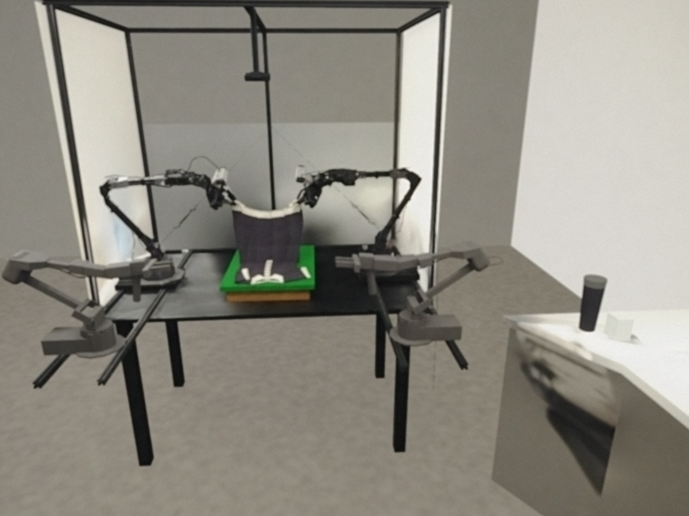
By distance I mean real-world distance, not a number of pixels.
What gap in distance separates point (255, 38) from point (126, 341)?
1.072m

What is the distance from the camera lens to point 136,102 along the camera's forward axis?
222.9 centimetres

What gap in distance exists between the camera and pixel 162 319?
1.788m

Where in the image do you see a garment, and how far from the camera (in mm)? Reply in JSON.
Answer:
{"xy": [269, 233], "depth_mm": 2154}

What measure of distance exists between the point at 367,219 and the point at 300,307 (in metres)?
0.797

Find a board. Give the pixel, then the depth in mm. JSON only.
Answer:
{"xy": [279, 288], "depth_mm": 1884}

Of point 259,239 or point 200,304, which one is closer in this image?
point 200,304

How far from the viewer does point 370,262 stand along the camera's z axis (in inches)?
58.89

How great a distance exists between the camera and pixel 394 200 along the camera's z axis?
247.0 cm

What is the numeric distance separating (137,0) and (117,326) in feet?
3.741

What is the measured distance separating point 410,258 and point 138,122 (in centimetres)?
150.9

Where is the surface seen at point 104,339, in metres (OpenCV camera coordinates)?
(-0.732, 0.250, 1.495)

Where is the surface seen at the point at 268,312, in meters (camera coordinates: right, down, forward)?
(-0.282, 0.201, 1.820)

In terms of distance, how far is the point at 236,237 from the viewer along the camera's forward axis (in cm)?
213.1

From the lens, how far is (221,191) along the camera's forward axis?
205.1cm

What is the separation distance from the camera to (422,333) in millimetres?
1556

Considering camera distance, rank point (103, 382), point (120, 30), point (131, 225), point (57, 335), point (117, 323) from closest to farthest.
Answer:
1. point (103, 382)
2. point (57, 335)
3. point (117, 323)
4. point (131, 225)
5. point (120, 30)

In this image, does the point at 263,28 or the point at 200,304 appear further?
the point at 263,28

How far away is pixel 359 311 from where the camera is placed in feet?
6.002
